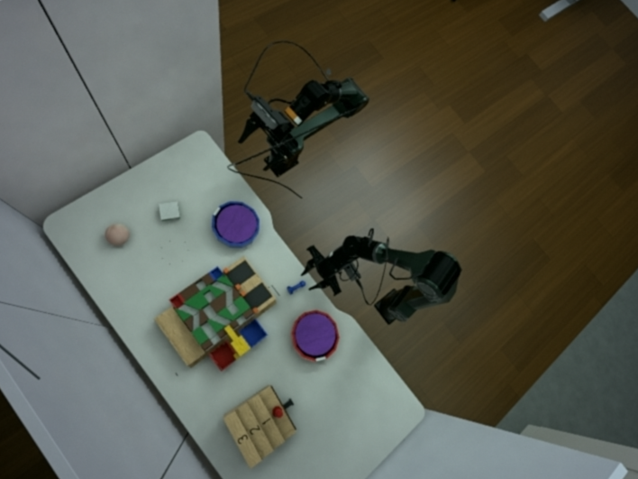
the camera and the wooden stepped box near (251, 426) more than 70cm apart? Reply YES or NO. YES.
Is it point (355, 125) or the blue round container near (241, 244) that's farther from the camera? Point (355, 125).
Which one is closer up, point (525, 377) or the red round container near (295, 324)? The red round container near (295, 324).
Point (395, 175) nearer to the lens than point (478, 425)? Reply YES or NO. NO.
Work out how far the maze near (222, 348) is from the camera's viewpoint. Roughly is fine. 121cm.
